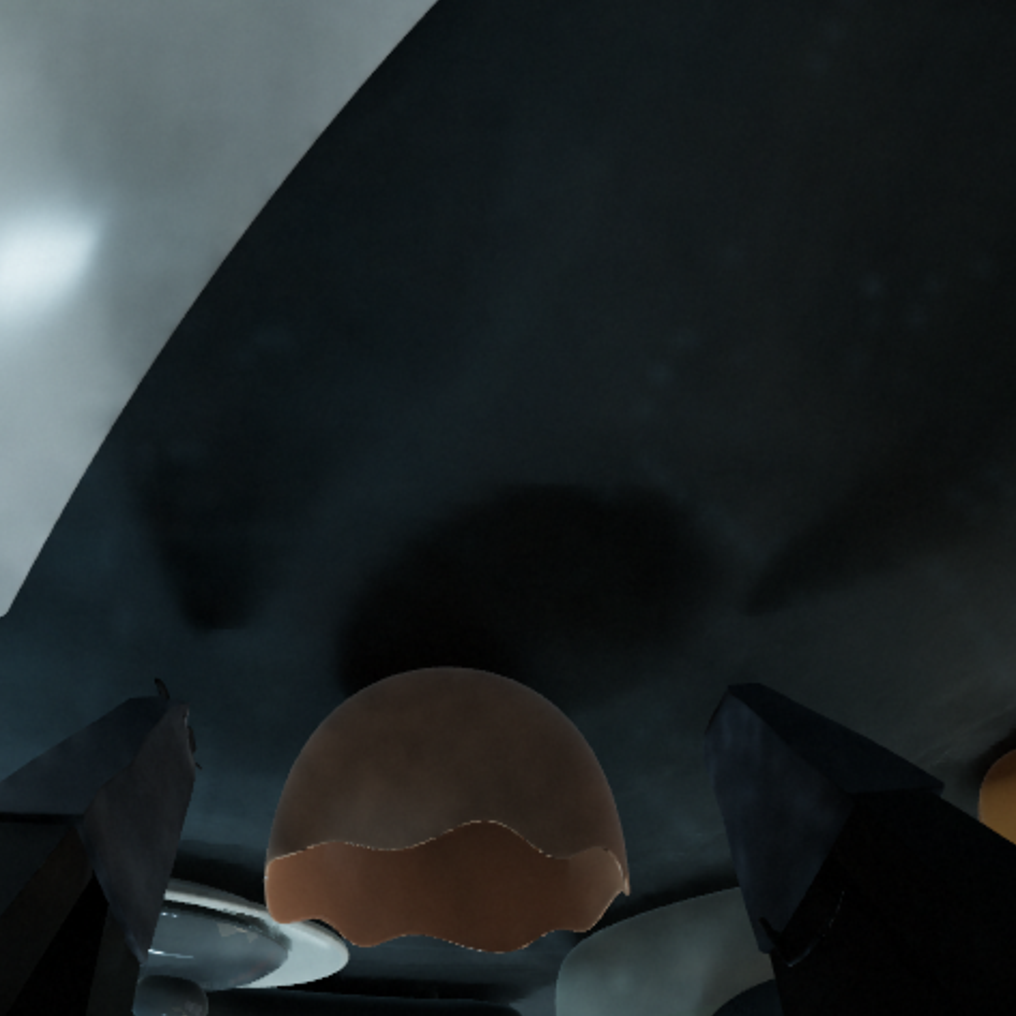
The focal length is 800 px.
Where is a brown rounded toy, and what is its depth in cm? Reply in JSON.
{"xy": [475, 858], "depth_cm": 11.1}
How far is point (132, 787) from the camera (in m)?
0.073
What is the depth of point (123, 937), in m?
0.072
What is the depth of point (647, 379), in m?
0.068
